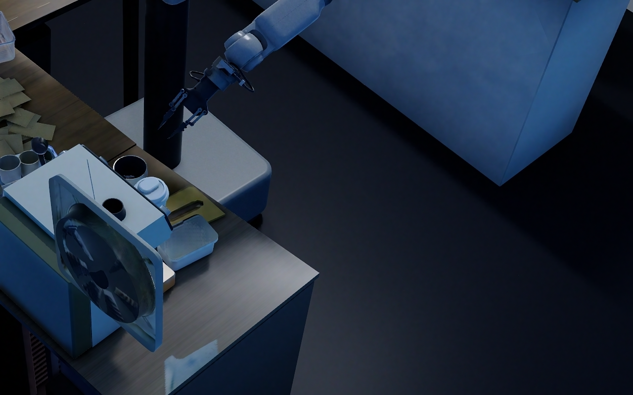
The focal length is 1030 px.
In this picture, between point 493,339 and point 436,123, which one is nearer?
point 493,339

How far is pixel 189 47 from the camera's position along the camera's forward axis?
4.35 metres

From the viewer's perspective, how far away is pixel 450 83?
395.4 centimetres

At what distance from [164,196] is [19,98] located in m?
0.67

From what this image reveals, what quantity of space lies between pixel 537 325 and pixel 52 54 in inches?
86.89

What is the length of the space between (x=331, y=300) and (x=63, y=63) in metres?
1.54

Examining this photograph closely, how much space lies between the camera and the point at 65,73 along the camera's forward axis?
13.577 feet

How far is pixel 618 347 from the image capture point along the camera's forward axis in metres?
3.58

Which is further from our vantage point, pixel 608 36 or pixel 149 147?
pixel 608 36

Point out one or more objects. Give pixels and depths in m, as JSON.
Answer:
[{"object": "rectangular card", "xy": [26, 117], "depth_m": 2.897}, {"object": "box", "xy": [200, 252], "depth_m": 2.625}]

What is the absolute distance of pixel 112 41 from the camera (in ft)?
14.13

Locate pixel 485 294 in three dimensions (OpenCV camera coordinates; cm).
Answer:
(60.3, 34.4, 366.5)

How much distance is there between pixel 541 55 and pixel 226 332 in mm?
1670

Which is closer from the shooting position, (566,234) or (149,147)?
(149,147)

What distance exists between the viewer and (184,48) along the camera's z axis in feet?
10.35

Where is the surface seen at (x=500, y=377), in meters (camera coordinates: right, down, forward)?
(0.615, 0.601, 3.435)

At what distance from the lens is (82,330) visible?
7.685 ft

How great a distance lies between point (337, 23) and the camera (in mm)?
4267
